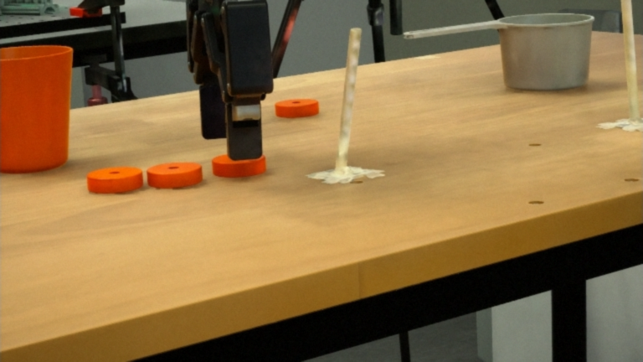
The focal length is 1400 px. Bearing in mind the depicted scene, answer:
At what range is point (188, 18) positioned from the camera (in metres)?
0.992

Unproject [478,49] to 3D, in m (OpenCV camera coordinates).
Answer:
(0.173, -0.145, 1.547)

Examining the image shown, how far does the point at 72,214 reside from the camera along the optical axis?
34.11 inches

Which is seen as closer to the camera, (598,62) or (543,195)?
(543,195)

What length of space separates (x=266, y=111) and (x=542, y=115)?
242 mm

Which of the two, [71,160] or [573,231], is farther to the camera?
[71,160]

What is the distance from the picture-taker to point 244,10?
0.869 metres

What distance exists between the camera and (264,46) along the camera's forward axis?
87.4 cm

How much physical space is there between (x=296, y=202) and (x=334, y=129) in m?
0.248

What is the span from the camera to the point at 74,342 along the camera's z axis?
0.636m

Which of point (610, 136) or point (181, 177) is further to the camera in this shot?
point (610, 136)

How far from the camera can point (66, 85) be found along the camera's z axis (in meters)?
1.001

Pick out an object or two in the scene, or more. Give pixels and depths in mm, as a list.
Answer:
- orange disc [294, 107]: 1162 mm
- grey cup [552, 65]: 1221 mm
- white peg [627, 26]: 1035 mm

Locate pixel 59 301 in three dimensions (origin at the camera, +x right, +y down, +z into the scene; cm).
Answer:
(-12.8, 5.9, 68.5)

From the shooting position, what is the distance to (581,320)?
62.73 inches

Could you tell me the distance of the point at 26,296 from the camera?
2.284 ft

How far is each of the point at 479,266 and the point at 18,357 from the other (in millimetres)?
273

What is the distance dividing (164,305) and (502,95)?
2.020 ft
